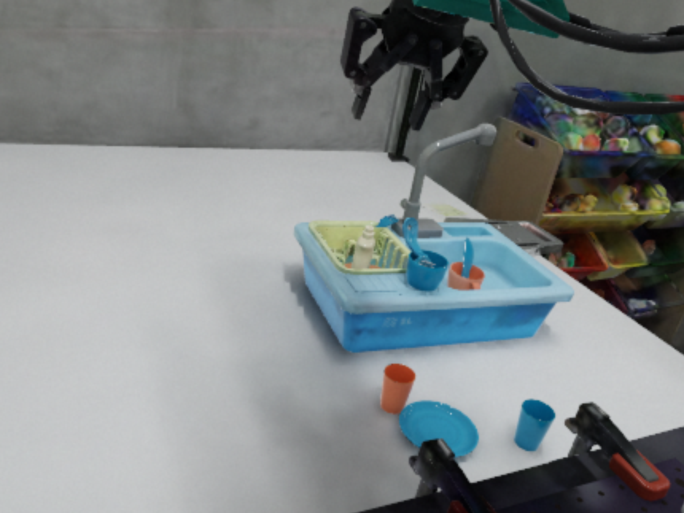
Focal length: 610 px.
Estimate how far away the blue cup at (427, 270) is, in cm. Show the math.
Physical size ≈ 5.3 cm
Edges: (407, 267), (445, 274)
Apparent size = √((445 - 407)² + (274 - 267)²) = 39 px
Distance = focal length · physical size / apparent size = 610 · 5.3 / 39 = 82.9 cm
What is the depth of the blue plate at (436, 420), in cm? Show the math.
Physical size ≈ 9.9 cm
Edges: (399, 417), (478, 437)
Apparent size = √((478 - 399)² + (437 - 417)²) = 81 px
Distance = focal length · physical size / apparent size = 610 · 9.9 / 81 = 74.6 cm
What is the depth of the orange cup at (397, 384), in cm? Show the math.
Physical size ≈ 6.4 cm
Edges: (393, 414), (400, 364)
Apparent size = √((400 - 393)² + (414 - 364)²) = 50 px
Distance = focal length · physical size / apparent size = 610 · 6.4 / 50 = 78.1 cm
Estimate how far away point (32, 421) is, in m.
0.686
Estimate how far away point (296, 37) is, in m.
1.584
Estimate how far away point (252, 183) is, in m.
1.449
